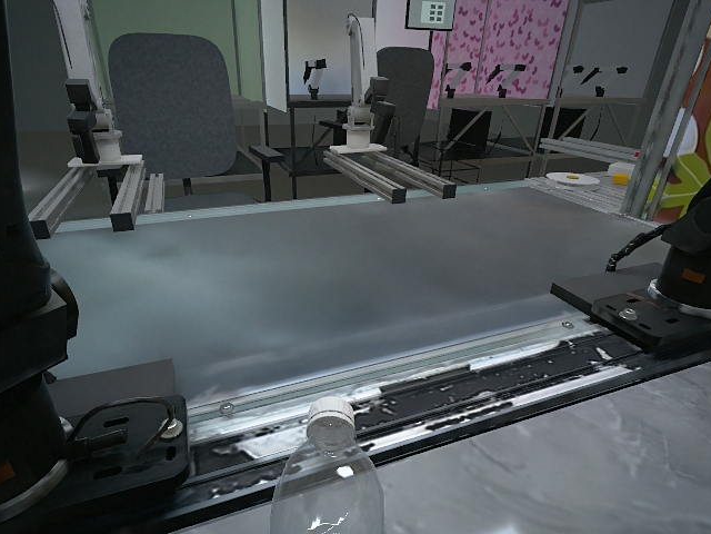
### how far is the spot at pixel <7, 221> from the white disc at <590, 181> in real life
107.0 cm

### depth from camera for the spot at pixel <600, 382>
36.6 cm

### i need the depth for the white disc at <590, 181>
96.0 cm

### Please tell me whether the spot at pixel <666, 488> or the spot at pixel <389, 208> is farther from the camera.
the spot at pixel <389, 208>

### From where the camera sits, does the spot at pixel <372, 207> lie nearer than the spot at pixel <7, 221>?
no

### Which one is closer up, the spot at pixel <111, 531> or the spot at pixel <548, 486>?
the spot at pixel <111, 531>

